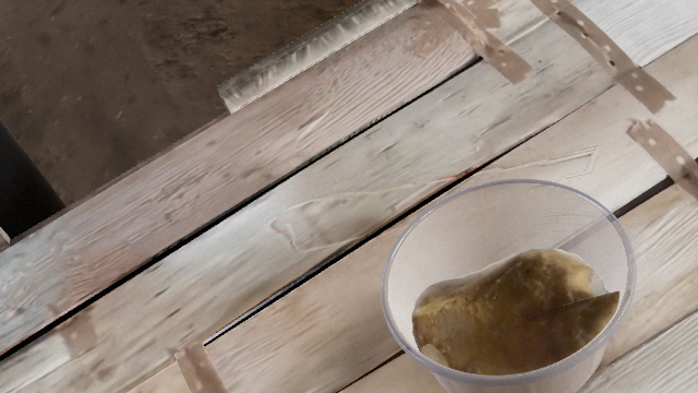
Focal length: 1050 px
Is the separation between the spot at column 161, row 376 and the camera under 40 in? Yep.
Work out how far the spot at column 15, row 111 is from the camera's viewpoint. 87.1 in, roughly.
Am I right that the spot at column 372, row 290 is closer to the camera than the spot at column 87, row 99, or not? Yep.
